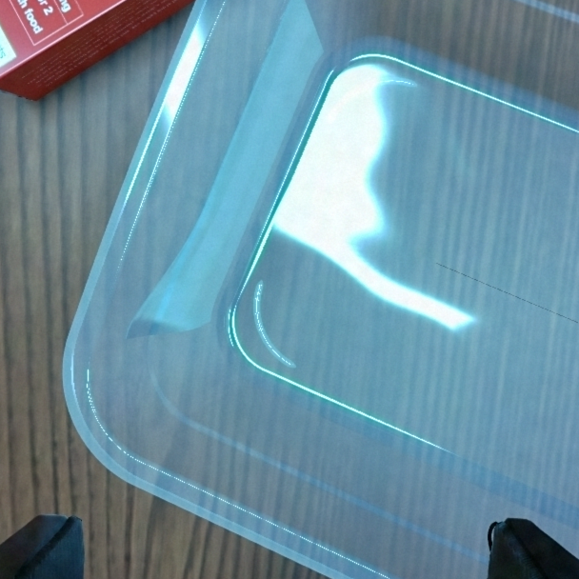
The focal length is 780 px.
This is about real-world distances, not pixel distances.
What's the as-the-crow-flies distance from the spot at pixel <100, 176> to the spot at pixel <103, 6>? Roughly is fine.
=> 0.06 m.
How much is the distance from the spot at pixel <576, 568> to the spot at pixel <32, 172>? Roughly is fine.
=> 0.23 m.
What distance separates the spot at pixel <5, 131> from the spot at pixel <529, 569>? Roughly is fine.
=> 0.23 m.
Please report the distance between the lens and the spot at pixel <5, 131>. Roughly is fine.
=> 0.26 m.
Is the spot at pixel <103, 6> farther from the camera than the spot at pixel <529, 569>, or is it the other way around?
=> The spot at pixel <103, 6>.
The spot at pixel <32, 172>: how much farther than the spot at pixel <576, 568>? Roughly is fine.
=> 0.18 m.
